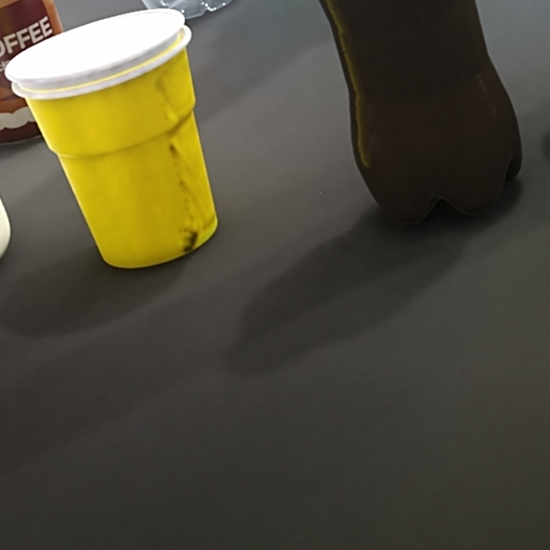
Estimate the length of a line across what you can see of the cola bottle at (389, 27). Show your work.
Actual span ≈ 5.2 cm
Opposite edges: (334, 42), (476, 4)
Span in the image = √((476 − 334)² + (42 − 4)²) = 147 px
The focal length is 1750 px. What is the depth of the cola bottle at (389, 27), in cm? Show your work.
Depth = focal length × actual span ÷ span in the image = 1750 × 5.2 ÷ 147 = 61.9 cm
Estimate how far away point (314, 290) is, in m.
0.630
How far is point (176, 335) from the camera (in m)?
0.632
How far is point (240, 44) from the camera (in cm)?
92.3
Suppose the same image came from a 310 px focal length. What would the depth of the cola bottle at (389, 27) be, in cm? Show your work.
Depth = focal length × actual span ÷ span in the image = 310 × 5.2 ÷ 147 = 11.0 cm
